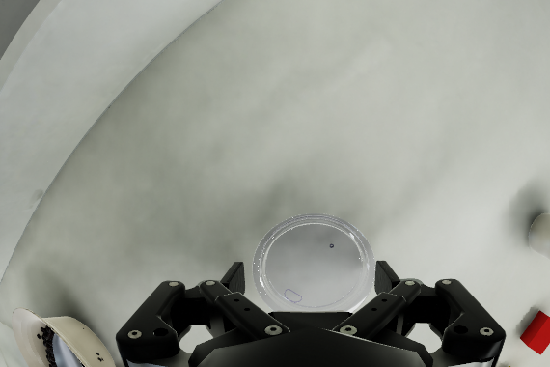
What is the fingertip distance to the surface at column 83, row 305, in inches? Roughly is fine. Reply in plain English. The distance separating the surface at column 83, row 305 from the fingertips is 9 in.
Tell me the sideways distance I'd have to cover to line up with the surface at column 99, row 325. Report lengths in inches. Roughly is fine. Reply in plain English. The off-center distance of the surface at column 99, row 325 from the gripper centerline is 8 in left.
How far is the surface at column 99, row 325 from the tool's pointing line, up or down, in the wrist camera image, in inches? Roughly is fine. Reply in plain English. According to the wrist camera, the surface at column 99, row 325 sits relative to the claw's center line at 3 in down.
What's the horizontal offset of the surface at column 73, row 288 from the tool tip in this view, in inches? Roughly is fine. Reply in plain English. The left-right offset of the surface at column 73, row 288 with respect to the end effector is 9 in left.
If I want the jaws centered on the surface at column 73, row 288 vertically in the wrist view, how far up or down do I go, in inches? Roughly is fine. Reply in plain English. The gripper's vertical error to the surface at column 73, row 288, expressed in its own frame, is 2 in down.
